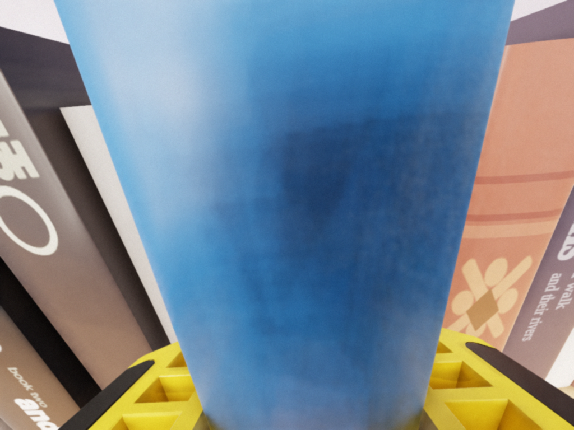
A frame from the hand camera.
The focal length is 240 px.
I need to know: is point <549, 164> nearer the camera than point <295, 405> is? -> no
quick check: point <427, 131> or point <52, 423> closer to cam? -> point <427, 131>
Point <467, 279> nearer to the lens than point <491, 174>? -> no
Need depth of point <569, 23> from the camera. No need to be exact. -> roughly 4 in
